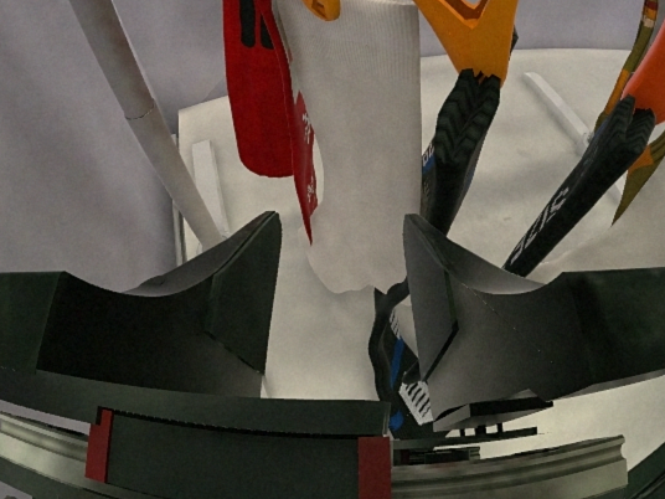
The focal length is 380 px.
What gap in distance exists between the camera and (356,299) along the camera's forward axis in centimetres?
40.8

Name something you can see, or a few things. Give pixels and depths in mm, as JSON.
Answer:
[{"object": "hanger stand", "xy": [117, 66], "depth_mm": 185}, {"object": "white sock", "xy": [383, 152], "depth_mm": 158}, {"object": "black sock", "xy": [452, 154], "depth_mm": 100}]

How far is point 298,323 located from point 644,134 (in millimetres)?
358

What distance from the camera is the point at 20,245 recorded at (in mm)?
177

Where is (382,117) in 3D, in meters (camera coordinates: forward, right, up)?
(0.143, 0.019, 0.051)

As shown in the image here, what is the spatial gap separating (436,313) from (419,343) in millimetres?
32

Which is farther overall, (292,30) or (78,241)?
(78,241)

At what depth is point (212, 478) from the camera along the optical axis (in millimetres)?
29

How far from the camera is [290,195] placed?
0.477 m

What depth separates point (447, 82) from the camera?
58.0cm

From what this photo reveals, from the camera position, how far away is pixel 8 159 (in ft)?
0.571

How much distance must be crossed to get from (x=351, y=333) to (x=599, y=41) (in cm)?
88.9

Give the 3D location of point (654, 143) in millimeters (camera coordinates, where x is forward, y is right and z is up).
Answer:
(243, 280, 92)

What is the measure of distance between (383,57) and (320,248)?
20.6 centimetres

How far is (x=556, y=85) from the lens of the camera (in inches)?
22.98

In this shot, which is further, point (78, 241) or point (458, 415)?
point (78, 241)

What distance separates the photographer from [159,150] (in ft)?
0.836

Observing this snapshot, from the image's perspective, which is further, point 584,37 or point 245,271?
point 584,37
